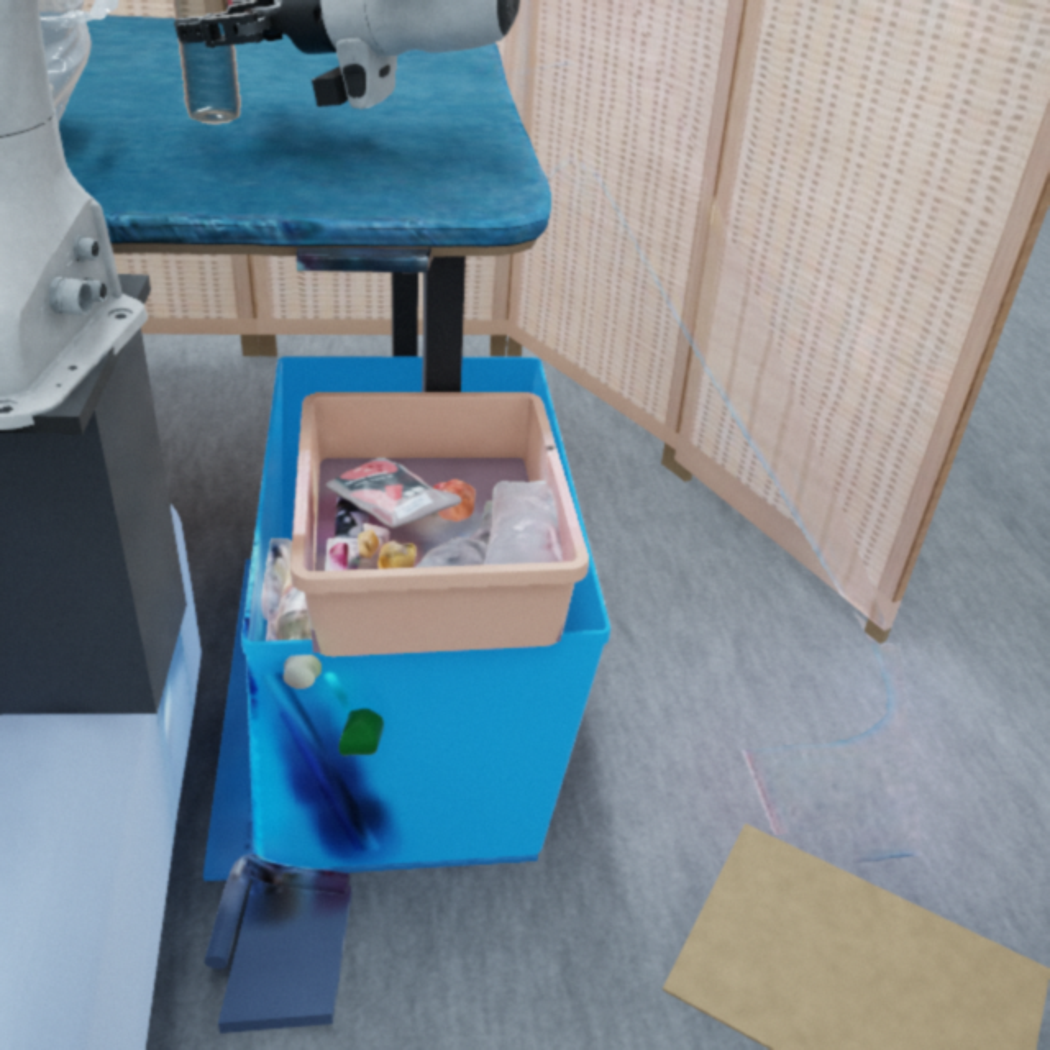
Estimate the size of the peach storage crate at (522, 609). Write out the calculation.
Physical size ≈ 26.5 cm
Opposite edges: (294, 524), (579, 524)
Size in pixels = 579 - 294 = 285 px
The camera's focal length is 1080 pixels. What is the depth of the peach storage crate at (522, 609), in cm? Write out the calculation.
Depth = focal length × physical size / size in pixels = 1080 × 26.5 / 285 = 100.4 cm
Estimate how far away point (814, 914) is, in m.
1.225
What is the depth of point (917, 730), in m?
1.466
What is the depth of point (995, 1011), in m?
1.146
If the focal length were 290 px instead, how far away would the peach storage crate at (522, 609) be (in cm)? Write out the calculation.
Depth = focal length × physical size / size in pixels = 290 × 26.5 / 285 = 27.0 cm
